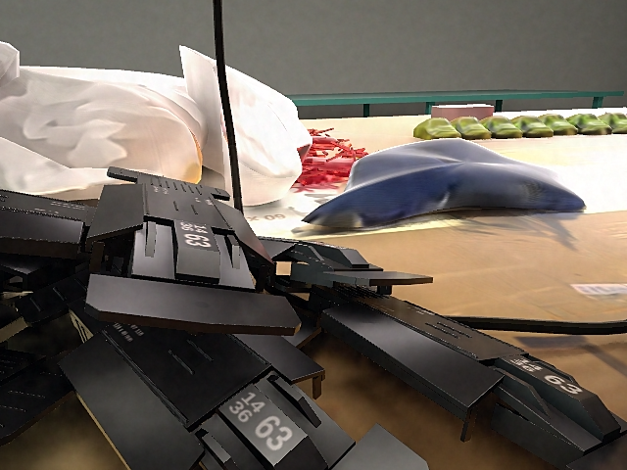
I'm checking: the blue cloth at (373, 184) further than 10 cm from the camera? yes
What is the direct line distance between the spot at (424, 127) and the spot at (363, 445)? Around 66 cm, point to point.
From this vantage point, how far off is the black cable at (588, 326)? I'd say 15 cm.
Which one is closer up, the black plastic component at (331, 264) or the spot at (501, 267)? The closer one is the black plastic component at (331, 264).
